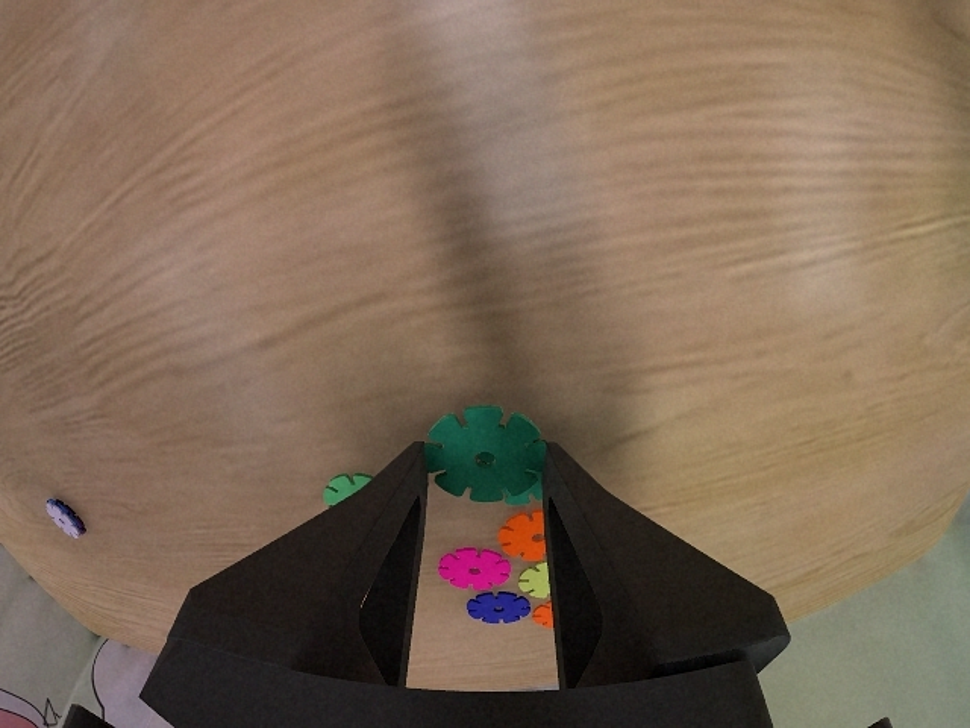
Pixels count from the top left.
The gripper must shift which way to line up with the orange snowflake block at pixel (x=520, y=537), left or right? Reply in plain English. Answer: For the orange snowflake block at pixel (x=520, y=537), it's right.
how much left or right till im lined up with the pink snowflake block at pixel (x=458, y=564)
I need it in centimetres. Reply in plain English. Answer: My estimate is 1.2 centimetres left.
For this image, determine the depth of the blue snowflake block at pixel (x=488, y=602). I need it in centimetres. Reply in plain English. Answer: The depth is 19.7 centimetres.
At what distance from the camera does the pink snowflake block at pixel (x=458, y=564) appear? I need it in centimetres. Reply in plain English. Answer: Roughly 18.1 centimetres.
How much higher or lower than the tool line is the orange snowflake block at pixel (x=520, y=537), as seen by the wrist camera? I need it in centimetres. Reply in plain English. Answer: You need 6.6 centimetres down.
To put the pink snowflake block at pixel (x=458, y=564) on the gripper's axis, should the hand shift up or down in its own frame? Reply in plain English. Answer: In gripper coordinates, the vertical direction toward the pink snowflake block at pixel (x=458, y=564) is down.
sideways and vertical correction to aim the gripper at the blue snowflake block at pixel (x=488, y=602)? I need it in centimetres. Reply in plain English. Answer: It needs 0.2 centimetres right and 12.0 centimetres down.
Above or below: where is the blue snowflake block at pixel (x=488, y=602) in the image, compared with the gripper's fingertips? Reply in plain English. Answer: The blue snowflake block at pixel (x=488, y=602) appears below the gripper's fingertips in the image.
